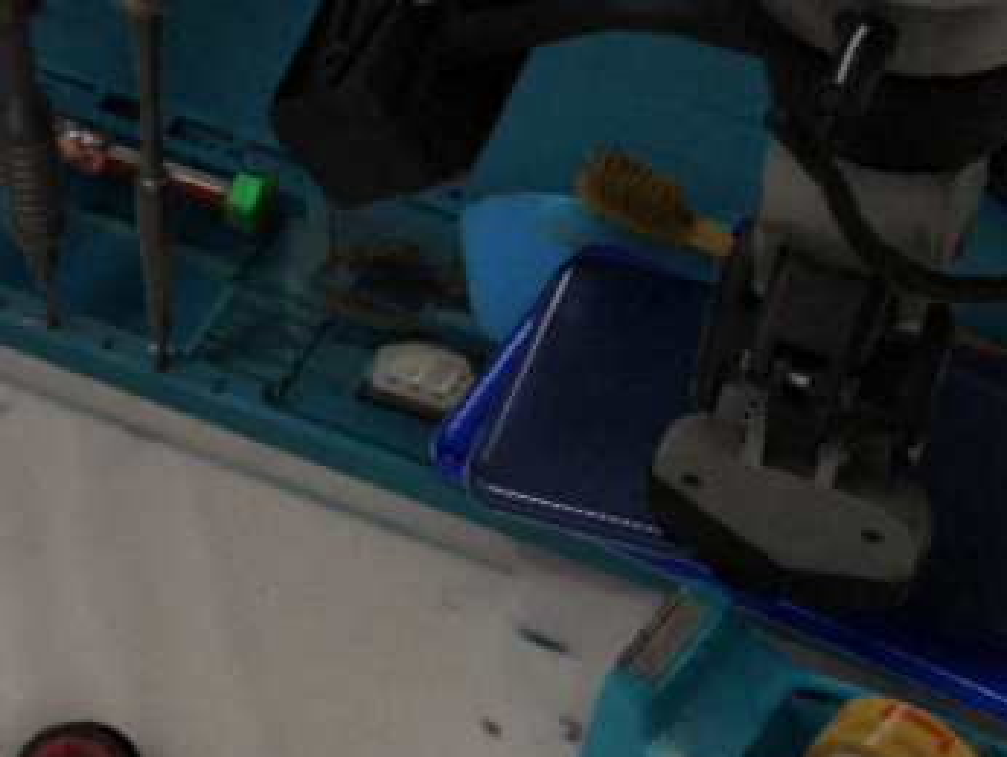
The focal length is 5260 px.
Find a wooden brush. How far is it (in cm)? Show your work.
Pixel: (679, 222)
Endpoints: (640, 235), (675, 177)
Size in pixels = sqrt((675 - 640)^2 + (235 - 177)^2) = 68 px
True size: about 1.6 cm
Depth = focal length * true size / size in pixels = 5260 * 1.6 / 68 = 123.8 cm
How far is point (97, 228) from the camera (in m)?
1.264
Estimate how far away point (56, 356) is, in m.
1.236
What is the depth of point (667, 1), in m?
1.042
